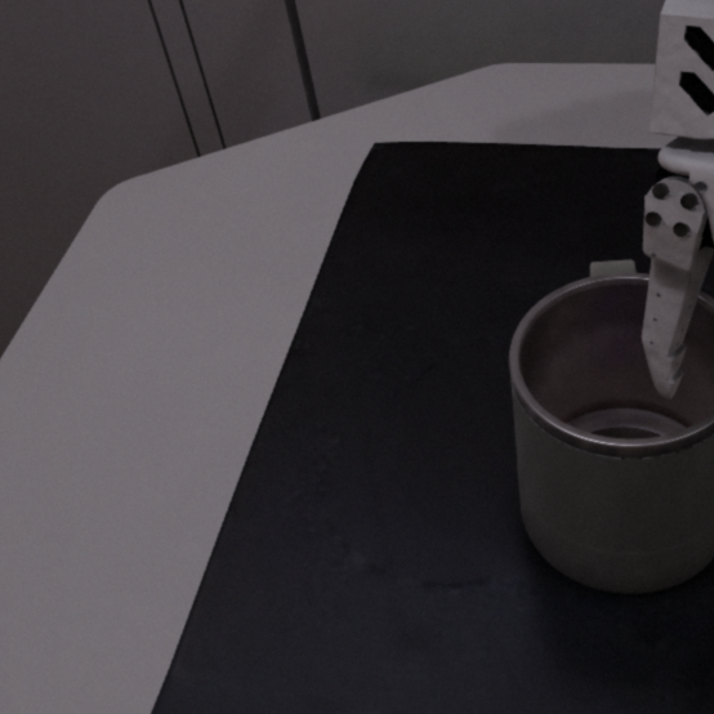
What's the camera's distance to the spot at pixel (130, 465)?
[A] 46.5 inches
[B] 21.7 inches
B
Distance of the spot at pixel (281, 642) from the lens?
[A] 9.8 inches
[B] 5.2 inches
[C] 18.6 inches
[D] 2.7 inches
C
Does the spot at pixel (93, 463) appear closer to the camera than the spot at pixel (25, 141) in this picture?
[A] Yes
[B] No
A
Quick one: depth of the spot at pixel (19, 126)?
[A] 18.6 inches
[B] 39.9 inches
B
